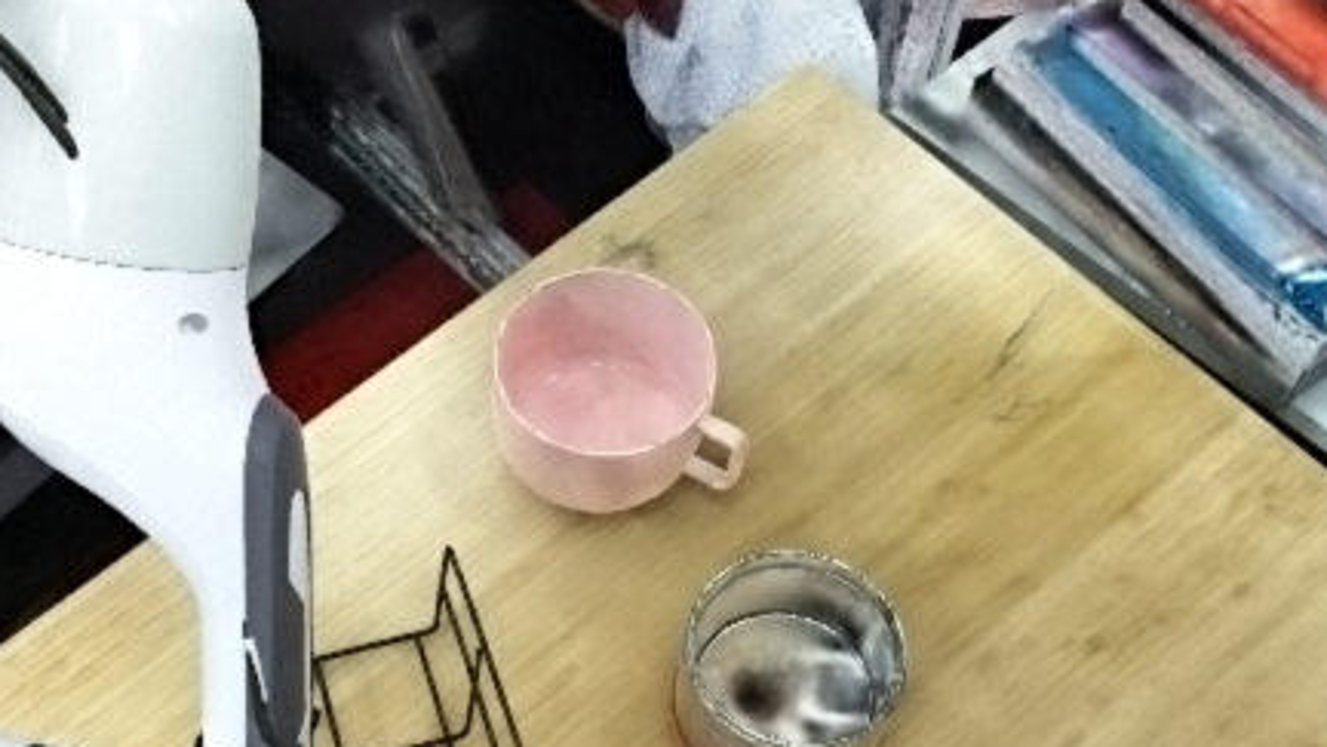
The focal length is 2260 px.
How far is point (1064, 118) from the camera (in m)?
1.431
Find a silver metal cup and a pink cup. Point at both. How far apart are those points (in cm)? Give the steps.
Silver metal cup: at (766, 683), depth ≈ 123.4 cm
Pink cup: at (612, 398), depth ≈ 135.7 cm
Difference in the image plane ≈ 17.0 cm
Depth difference = 135.7 - 123.4 = 12.3 cm
Straight-line distance = √(difference in the image plane² + depth difference²) = √(17.0² + 12.3²) = 21.0 cm
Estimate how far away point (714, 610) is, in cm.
122.5
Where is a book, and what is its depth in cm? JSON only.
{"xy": [1150, 265], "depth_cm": 143.8}
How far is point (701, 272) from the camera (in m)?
1.414
